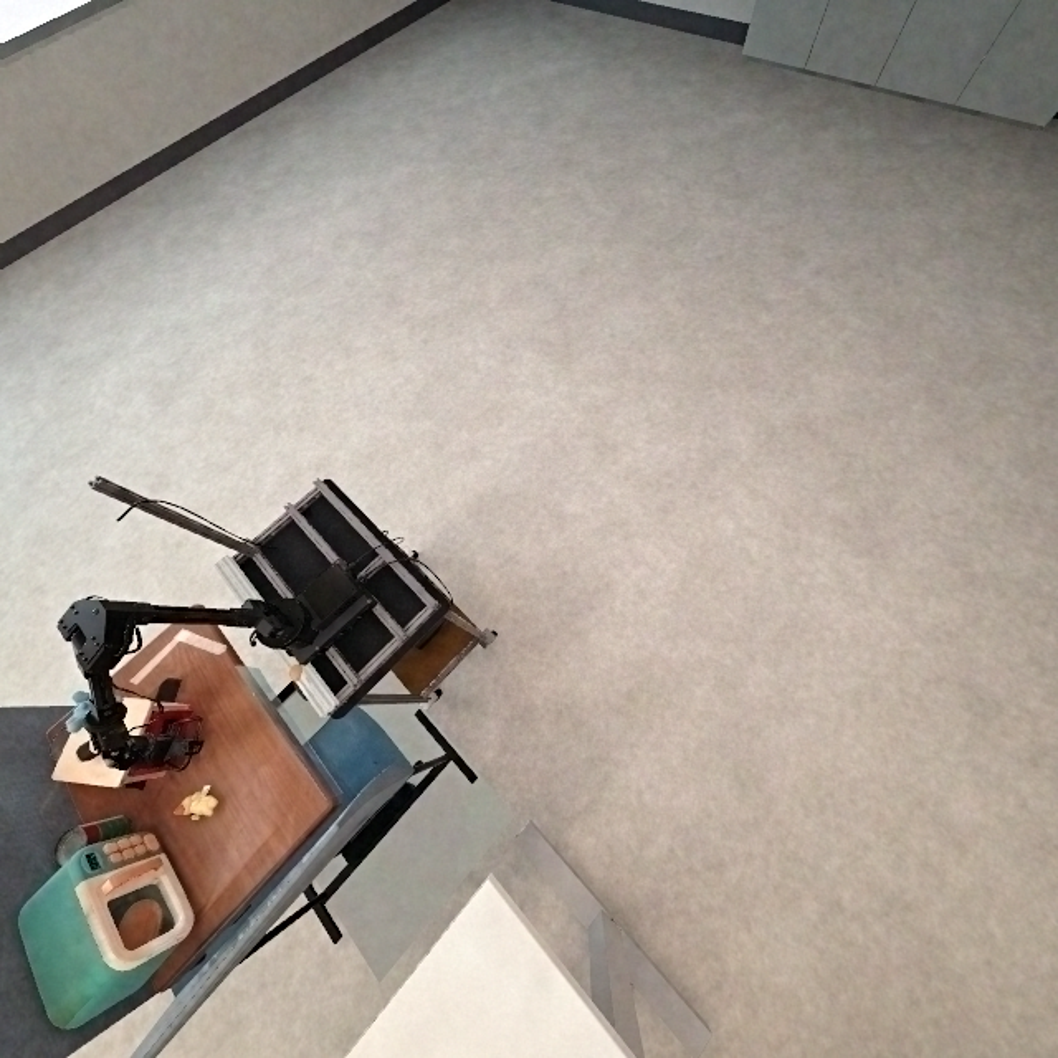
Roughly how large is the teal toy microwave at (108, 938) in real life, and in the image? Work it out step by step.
Physical size ≈ 23.6 cm
Edge pixels: (64, 866), (139, 988)
Size in the image = √((139 − 64)² + (988 − 866)²) = 143 px
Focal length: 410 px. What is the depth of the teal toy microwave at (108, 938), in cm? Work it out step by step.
Distance from the camera = focal length × physical size / size in the image = 410 × 23.6 / 143 = 67.7 cm
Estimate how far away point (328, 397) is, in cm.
206.7
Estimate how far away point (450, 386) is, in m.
2.009
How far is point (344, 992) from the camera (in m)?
1.185
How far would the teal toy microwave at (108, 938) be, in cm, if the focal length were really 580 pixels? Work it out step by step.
Distance from the camera = focal length × physical size / size in the image = 580 × 23.6 / 143 = 95.7 cm
